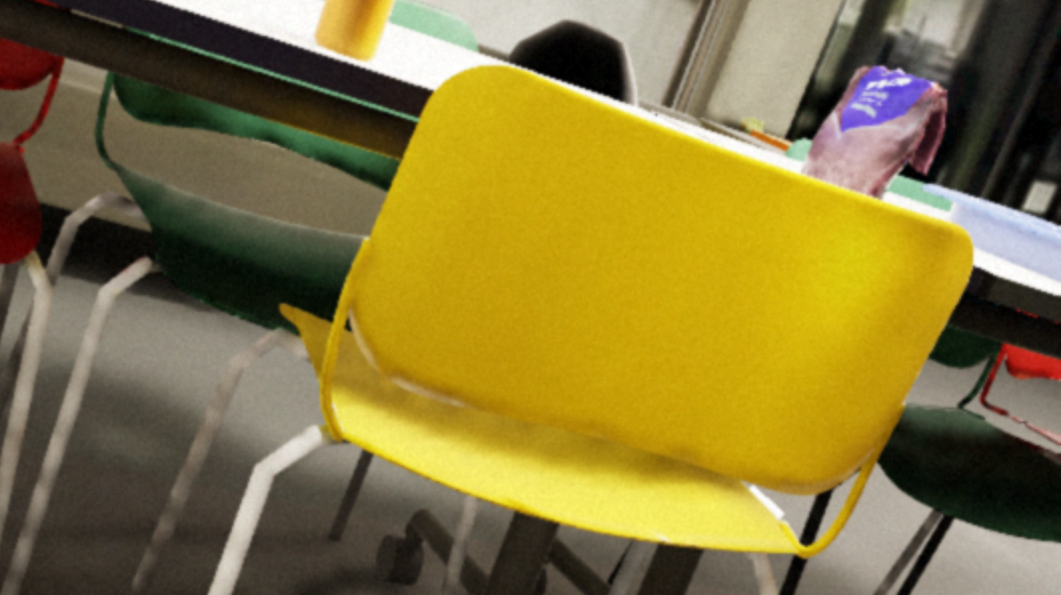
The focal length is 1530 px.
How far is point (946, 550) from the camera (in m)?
3.40
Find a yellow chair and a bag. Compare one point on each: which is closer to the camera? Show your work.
Yellow chair: pixel (544, 378), depth ≈ 116.2 cm
Bag: pixel (852, 140), depth ≈ 148.0 cm
Depths: 116.2 < 148.0
Closer to the camera: yellow chair
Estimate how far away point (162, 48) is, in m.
1.48
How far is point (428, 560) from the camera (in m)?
2.28
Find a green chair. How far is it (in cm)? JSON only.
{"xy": [950, 460], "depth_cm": 204.0}
